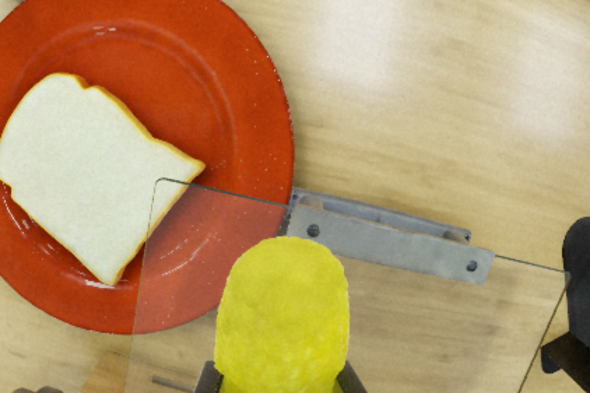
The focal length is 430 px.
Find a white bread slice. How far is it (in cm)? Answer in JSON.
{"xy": [80, 154], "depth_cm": 26.6}
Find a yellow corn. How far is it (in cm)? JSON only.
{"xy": [266, 346], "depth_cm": 9.9}
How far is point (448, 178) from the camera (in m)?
0.29
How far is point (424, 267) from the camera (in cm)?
24.2
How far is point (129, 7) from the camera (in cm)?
25.2
